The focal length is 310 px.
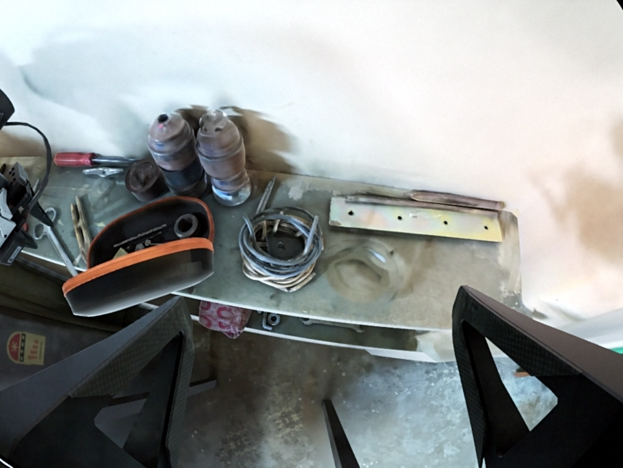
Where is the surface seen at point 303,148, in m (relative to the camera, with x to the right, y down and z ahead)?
(-0.009, -0.098, 0.351)

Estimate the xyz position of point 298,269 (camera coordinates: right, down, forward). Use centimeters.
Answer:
(-1.3, 3.6, 31.8)

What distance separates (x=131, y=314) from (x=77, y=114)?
1.672 m

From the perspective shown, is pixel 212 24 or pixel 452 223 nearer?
pixel 212 24

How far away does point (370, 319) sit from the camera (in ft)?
1.100

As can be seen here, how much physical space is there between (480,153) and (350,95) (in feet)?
0.525

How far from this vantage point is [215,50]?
0.751 feet

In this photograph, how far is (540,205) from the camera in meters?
0.328

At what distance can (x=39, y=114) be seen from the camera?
31.1cm

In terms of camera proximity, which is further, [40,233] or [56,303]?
[56,303]

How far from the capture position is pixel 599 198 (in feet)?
0.713

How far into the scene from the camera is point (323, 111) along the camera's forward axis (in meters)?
0.290

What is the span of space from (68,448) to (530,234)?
0.462 m

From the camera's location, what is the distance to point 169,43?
220 mm

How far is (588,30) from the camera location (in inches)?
5.10

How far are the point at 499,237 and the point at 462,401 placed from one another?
158.7 centimetres

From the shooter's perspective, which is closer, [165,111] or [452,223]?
[165,111]

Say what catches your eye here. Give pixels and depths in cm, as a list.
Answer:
- red handled screwdriver [82,158]: 39.3 cm
- metal plate [455,225]: 37.1 cm
- coiled cable [247,229]: 33.3 cm
- brownish rounded cylinder [221,163]: 30.2 cm
- long narrow bar [479,212]: 37.4 cm
- brownish ribbed cylinder [164,145]: 28.9 cm
